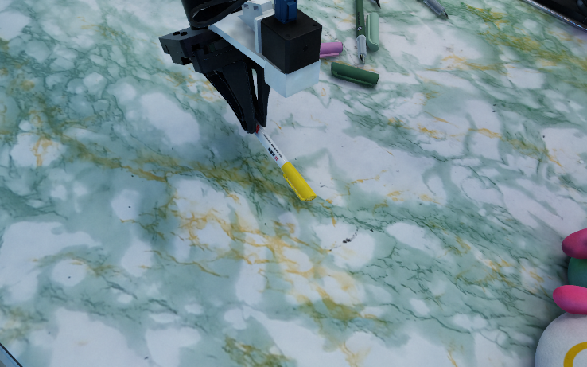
**Question:** I want to know how far the white pen at <274, 149> is from the camera. Report lengths in millimetres. Answer in JSON.
**Answer:** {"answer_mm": 354}

**Question:** Let me check the distance from the white pen at <274, 149> to the yellow pen cap at <308, 195>. Report lengths in millimetres. Answer in JSON.
**Answer:** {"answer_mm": 57}

**Question:** Tell me if the light green pen cap at <373, 33> is nearer to the camera than 300 mm. Answer in JSON.
**Answer:** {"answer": false}

**Question:** If I'm looking through this camera, how far away is the yellow pen cap at <308, 195>? Report lengths in millimetres. Answer in JSON.
**Answer:** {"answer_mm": 335}

**Question:** How much distance separates the camera from the pink pen cap at <326, 48>? Report lengths in millimetres. Answer in JSON.
**Answer:** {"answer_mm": 451}

**Question:** closest to cam between point <37, 366> and the dark green pen cap at <363, 80>? Answer in JSON.
**Answer:** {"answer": "point <37, 366>"}

**Question:** How far does point <448, 179> lie from the point of view of this shot? Report lengths in millimetres. Answer in JSON.
**Answer:** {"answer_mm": 397}

**Question:** Q: distance between the light green pen cap at <373, 33> and the pink pen cap at <326, 48>? Report lengths in millimetres. Answer in JSON.
**Answer:** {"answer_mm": 67}

